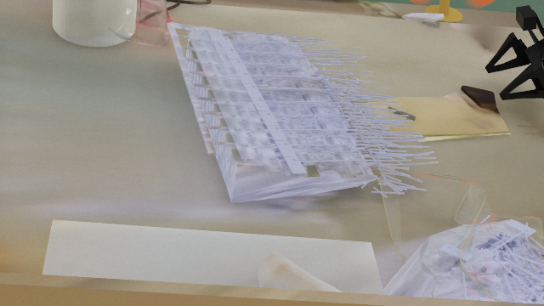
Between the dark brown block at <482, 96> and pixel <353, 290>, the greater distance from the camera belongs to the dark brown block at <482, 96>.
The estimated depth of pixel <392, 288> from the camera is 41.8 in.
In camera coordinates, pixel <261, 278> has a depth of 32.5 in.
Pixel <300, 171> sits 45.4 in from the camera.
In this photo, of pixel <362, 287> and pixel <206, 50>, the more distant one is pixel <206, 50>.
